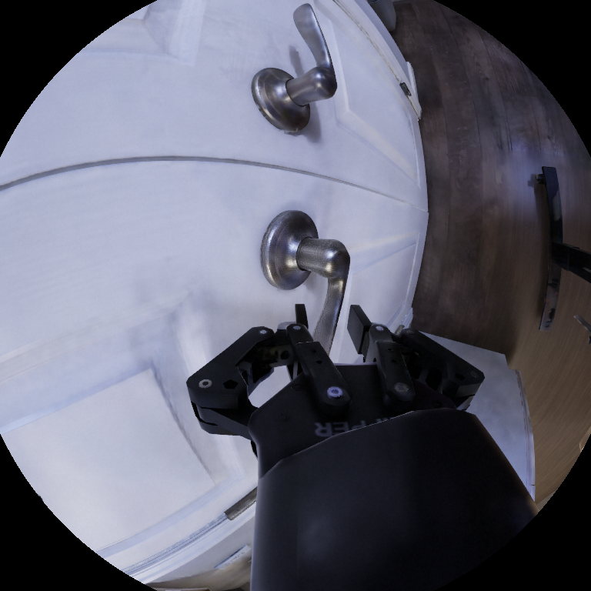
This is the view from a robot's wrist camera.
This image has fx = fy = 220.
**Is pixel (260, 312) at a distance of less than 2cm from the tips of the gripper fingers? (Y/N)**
N.

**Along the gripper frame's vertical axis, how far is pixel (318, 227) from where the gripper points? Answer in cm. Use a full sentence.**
The up/down offset of pixel (318, 227) from the tool axis, in the gripper frame, is 6.3cm up.

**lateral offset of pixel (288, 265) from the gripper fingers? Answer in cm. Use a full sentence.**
The left/right gap between the gripper fingers and pixel (288, 265) measures 2.9cm left.

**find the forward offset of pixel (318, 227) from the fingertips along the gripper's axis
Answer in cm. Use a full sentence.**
Along the gripper's pointing direction, pixel (318, 227) lies ahead of the fingertips by 6.4cm.

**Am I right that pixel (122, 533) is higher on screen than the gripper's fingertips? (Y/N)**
N.

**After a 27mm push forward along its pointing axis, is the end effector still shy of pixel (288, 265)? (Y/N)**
N.

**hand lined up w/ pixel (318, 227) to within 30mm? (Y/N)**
N.

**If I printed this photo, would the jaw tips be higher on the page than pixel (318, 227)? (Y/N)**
N.

